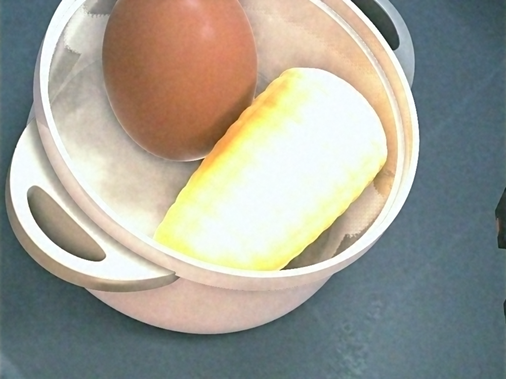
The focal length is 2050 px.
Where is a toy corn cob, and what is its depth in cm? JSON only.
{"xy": [296, 187], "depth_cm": 59.8}
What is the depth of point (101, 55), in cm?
65.5
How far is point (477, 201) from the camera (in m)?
0.686
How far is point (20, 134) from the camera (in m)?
0.642
